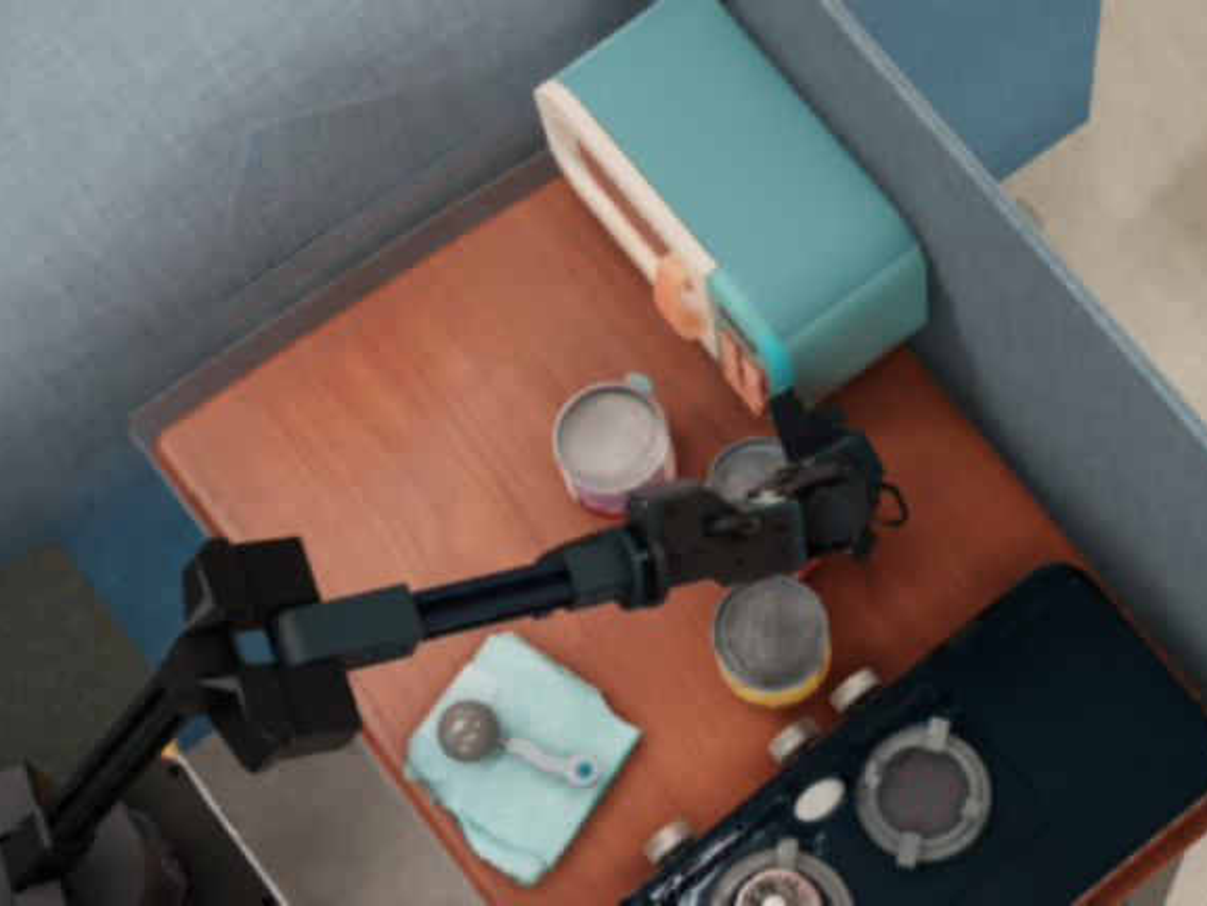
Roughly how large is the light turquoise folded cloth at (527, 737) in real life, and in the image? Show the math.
Real size ≈ 10.7 cm
Edges: (462, 830), (573, 673)
Size in the image = √((573 - 462)² + (830 - 673)²) = 192 px
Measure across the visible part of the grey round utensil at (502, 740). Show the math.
Real size ≈ 9.2 cm
Edges: (438, 724), (599, 764)
Size in the image = √((599 - 438)² + (764 - 724)²) = 166 px
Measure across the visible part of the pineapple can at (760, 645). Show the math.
Real size ≈ 6.3 cm
Edges: (716, 657), (827, 629)
Size in the image = √((827 - 716)² + (657 - 629)²) = 114 px
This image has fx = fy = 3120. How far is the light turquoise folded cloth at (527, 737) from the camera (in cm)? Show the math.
Distance from the camera = focal length × real size / size in the image = 3120 × 10.7 / 192 = 173.9 cm
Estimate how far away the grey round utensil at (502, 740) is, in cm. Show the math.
Distance from the camera = focal length × real size / size in the image = 3120 × 9.2 / 166 = 172.9 cm
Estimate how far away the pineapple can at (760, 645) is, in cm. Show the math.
Distance from the camera = focal length × real size / size in the image = 3120 × 6.3 / 114 = 172.4 cm
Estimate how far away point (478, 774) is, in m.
1.744
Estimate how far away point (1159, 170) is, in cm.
257.5
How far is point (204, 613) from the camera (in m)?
1.437
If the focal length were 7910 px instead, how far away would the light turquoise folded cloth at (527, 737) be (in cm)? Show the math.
Distance from the camera = focal length × real size / size in the image = 7910 × 10.7 / 192 = 440.8 cm
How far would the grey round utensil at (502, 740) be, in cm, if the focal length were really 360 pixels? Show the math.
Distance from the camera = focal length × real size / size in the image = 360 × 9.2 / 166 = 20.0 cm
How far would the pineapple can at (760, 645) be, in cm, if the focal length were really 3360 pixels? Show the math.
Distance from the camera = focal length × real size / size in the image = 3360 × 6.3 / 114 = 185.7 cm
